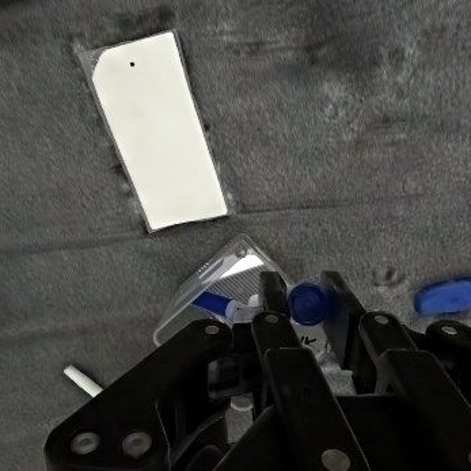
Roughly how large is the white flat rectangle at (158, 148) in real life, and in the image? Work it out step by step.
True span: about 13.7 cm
Edge pixels: (126, 40), (181, 222)
Span in the image = sqrt((181 - 126)^2 + (222 - 40)^2) = 190 px
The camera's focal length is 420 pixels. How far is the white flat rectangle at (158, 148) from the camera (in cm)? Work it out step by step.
Distance from the camera = focal length * true span / span in the image = 420 * 13.7 / 190 = 30.3 cm
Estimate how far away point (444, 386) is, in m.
0.09
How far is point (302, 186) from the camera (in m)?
0.35
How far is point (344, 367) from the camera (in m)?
0.14
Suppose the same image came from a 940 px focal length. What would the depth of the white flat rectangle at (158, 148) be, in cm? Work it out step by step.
Distance from the camera = focal length * true span / span in the image = 940 * 13.7 / 190 = 67.8 cm
